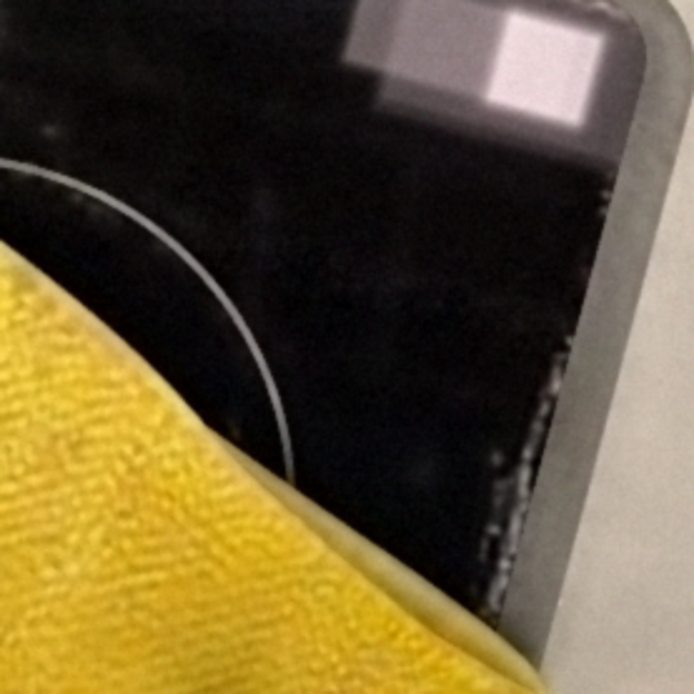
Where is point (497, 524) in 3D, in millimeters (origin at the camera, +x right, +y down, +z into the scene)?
(20, 24, 174)

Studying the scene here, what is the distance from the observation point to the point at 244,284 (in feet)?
0.553

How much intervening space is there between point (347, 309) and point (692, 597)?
6.3cm

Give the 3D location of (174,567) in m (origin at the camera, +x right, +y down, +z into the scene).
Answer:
(-0.021, 0.027, 0.156)

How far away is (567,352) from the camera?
0.573ft

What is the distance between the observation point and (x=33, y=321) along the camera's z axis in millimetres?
152

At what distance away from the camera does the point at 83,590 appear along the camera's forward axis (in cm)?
15.5

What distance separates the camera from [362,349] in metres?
0.171

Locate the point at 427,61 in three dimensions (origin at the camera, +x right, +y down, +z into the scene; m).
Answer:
(0.010, -0.038, 0.171)

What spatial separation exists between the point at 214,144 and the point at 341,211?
0.019 m

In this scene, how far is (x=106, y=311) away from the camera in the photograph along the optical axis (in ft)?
0.545

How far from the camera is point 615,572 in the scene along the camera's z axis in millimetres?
181

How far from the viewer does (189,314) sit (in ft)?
0.550

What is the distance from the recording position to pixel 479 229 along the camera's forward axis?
0.173 meters
